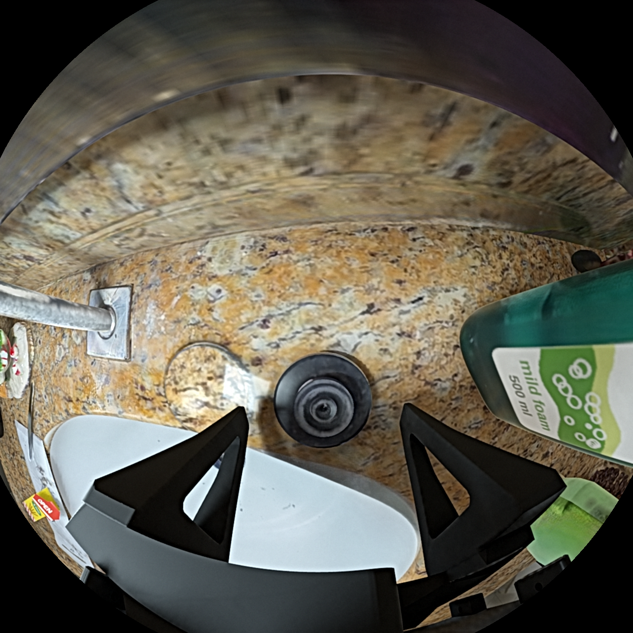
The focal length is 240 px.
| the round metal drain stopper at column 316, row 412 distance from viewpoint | 10.0 centimetres |
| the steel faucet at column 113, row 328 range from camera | 12.1 centimetres |
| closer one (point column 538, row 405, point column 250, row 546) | Point column 538, row 405 |
